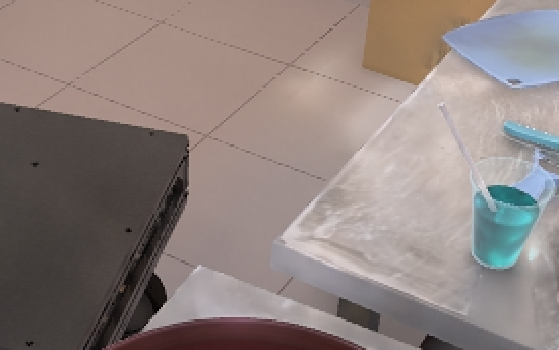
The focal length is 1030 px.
> Please report the distance between the lens and pixel 431,47.
(A) 6.7 metres
(B) 10.8 metres
(C) 4.2 metres
(D) 2.6 metres
(D)
> Compute the norm of the vector from pixel 61,186 to pixel 15,348.
(A) 0.6 metres
(B) 0.3 metres
(B)
> Camera-wise, pixel 411,25 or pixel 61,186, which is closer?
(A) pixel 61,186
(B) pixel 411,25
(A)
> From the camera, how far is pixel 167,180?
(A) 1.6 metres
(B) 0.8 metres
(C) 3.2 metres
(D) 6.3 metres
(A)
> Estimate depth: pixel 106,230.
(A) 1.5 metres
(B) 2.7 metres
(A)
> For this image, is pixel 15,348 less than 0.54 metres away from the camera?
(A) Yes
(B) No
(B)
